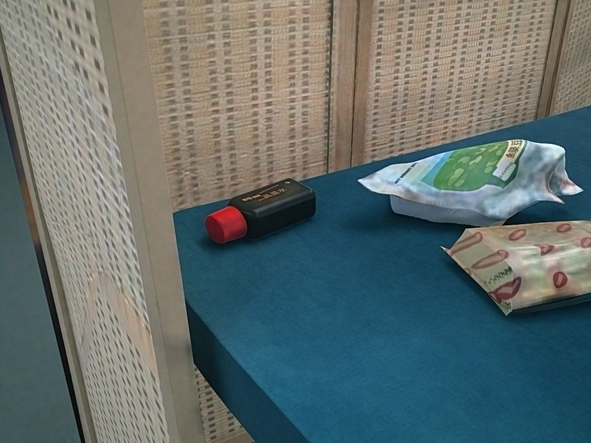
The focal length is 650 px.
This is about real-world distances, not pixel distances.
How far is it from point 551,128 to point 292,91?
15.04 inches

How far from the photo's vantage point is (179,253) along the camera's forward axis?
0.580m

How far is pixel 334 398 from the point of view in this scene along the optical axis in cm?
42.5

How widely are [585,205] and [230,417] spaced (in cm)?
81.0

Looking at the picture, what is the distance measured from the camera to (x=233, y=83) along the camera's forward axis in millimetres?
955

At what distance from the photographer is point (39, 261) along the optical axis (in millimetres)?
935

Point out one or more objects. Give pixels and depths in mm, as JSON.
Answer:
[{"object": "beige package", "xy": [503, 269], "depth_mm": 505}, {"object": "small black bottle", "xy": [261, 216], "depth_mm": 588}]

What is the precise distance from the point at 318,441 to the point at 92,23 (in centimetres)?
30.1

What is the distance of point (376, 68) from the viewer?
3.504 feet

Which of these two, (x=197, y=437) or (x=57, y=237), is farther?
(x=57, y=237)

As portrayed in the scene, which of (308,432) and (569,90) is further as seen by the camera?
(569,90)

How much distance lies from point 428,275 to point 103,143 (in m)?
0.284

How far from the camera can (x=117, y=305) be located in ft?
2.042

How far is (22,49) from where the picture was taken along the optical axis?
668mm

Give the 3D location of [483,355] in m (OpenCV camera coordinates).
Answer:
(0.133, 0.095, 0.463)

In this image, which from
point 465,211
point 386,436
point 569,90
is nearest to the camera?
point 386,436

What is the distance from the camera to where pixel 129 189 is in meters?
0.425

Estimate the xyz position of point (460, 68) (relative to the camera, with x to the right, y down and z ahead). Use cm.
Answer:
(29.6, -27.4, 117.0)
